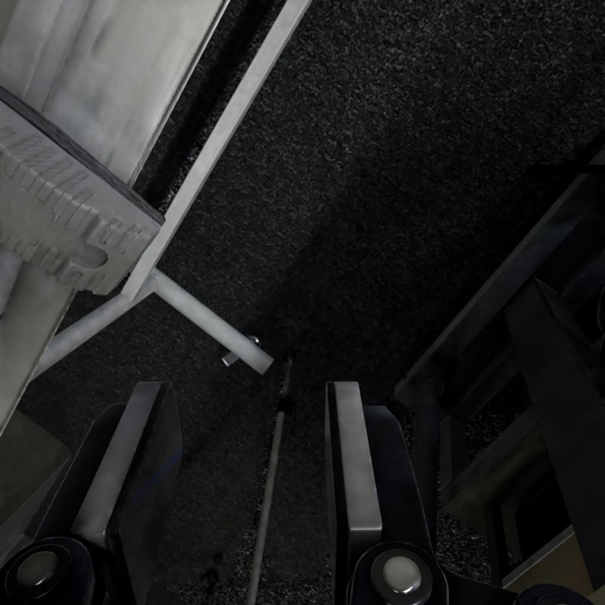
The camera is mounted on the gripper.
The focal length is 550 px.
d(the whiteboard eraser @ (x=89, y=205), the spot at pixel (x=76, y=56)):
10.7 centimetres
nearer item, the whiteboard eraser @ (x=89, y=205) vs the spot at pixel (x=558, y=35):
The whiteboard eraser @ (x=89, y=205)
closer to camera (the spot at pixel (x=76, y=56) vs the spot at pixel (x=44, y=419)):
The spot at pixel (x=76, y=56)
